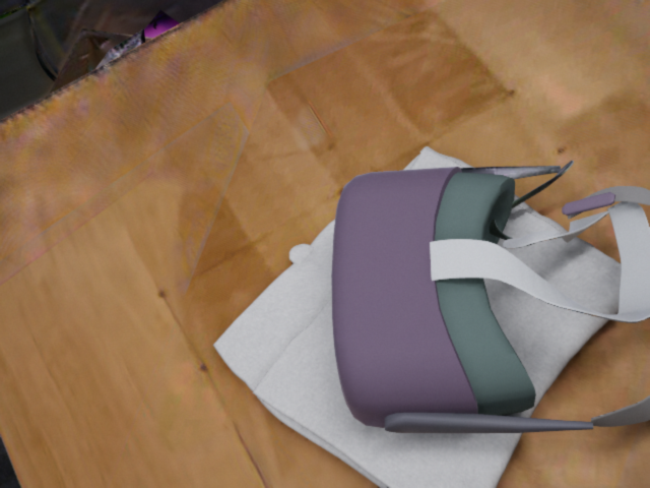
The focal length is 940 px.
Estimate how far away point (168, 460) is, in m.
0.620
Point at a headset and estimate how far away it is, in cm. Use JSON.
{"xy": [428, 346], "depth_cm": 52.6}
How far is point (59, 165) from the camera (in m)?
0.756
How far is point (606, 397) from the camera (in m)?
0.596
